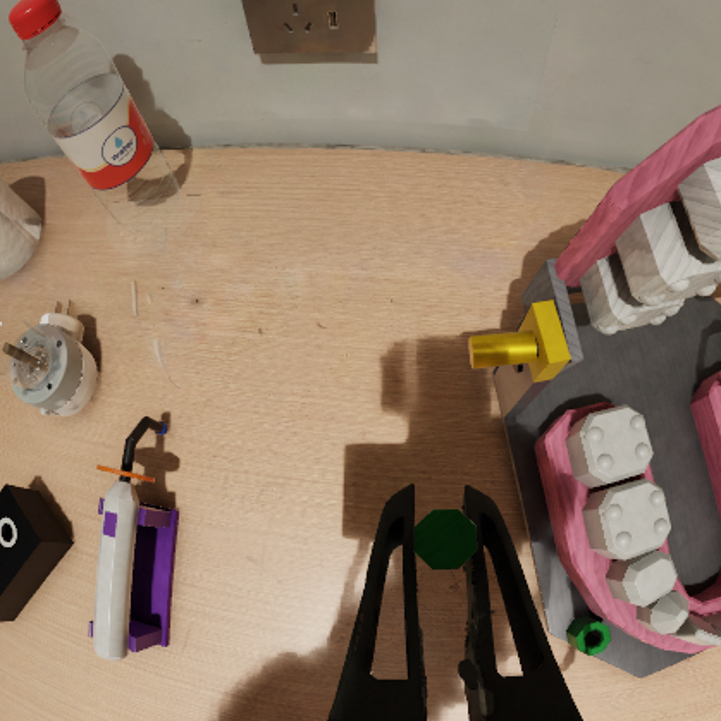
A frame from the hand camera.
Assess if the clear bottle at (104, 145) is at a larger distance from the camera than the white paper roll at (7, 229).
Answer: No.
How far is the surface at (627, 28) from me, looking through this camera?
Answer: 8.9 inches.
Does the surface at (43, 300) appear deeper in the image than the surface at (155, 642)?
Answer: Yes.
What's the depth to the surface at (431, 492)?
Answer: 11.3 inches.
Taking depth into account, what's the distance between the clear bottle at (104, 145) and the surface at (155, 642)?
Answer: 12.4 inches.
Distance of the surface at (181, 116) from the lens?
Answer: 14.3 inches.
Depth reading at the surface at (441, 666)?
Answer: 9.9 inches.
